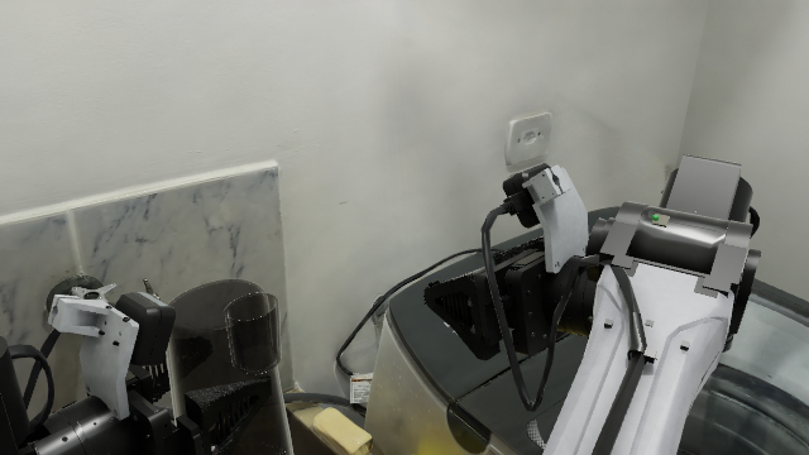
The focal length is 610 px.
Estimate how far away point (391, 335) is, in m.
0.81
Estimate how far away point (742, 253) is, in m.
0.31
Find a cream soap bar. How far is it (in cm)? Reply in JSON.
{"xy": [358, 437], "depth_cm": 81.8}
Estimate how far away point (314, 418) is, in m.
0.85
